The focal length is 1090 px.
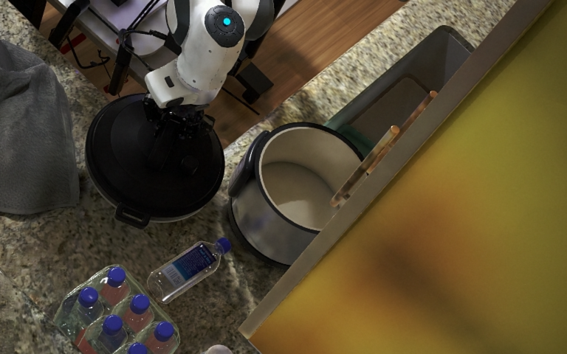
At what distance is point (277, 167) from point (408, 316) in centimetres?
109.6

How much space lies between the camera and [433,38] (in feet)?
8.922

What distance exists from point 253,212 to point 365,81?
56.7cm

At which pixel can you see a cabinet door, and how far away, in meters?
(422, 133), 0.970 meters

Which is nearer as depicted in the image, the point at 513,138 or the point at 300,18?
the point at 513,138

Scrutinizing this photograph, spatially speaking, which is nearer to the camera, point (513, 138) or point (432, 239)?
point (513, 138)

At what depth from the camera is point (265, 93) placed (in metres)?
3.388

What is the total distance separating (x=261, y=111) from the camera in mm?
3433

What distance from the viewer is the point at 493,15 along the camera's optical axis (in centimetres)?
275.3

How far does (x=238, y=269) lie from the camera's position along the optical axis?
2.130 meters

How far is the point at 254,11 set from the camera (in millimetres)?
1822

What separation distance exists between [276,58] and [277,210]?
160.8 cm

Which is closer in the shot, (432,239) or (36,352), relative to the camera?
(432,239)

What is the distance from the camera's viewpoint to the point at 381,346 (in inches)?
47.75

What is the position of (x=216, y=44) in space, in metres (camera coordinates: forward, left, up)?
(1.722, 0.106, 0.210)

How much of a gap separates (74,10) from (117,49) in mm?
117

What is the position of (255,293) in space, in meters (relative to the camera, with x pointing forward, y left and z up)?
(2.117, 0.054, -0.227)

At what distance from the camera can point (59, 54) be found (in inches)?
87.71

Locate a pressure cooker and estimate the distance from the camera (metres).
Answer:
(280, 251), 2.093 metres
